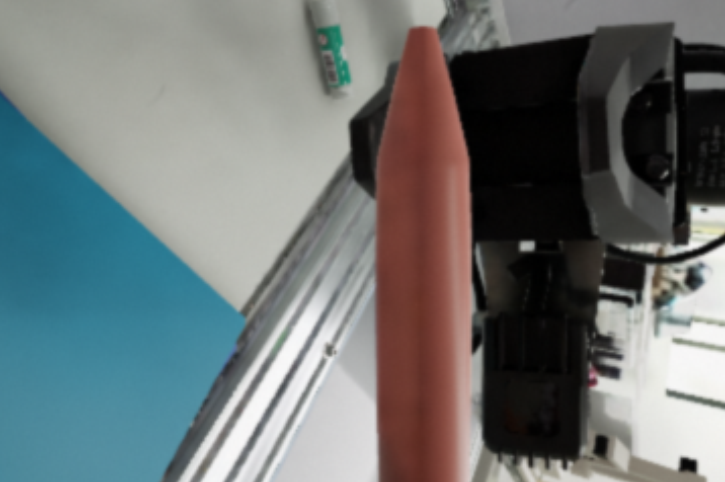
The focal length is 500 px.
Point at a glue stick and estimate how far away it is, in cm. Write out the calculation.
Position in the image: (339, 55)
Edges: (327, 26), (343, 98)
Size in pixels = √((343 - 327)² + (98 - 26)²) = 74 px
Physical size ≈ 5.8 cm
Depth = focal length × physical size / size in pixels = 500 × 5.8 / 74 = 39.2 cm
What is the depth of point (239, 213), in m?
0.360
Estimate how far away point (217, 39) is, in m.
0.331
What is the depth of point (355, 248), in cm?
46.6
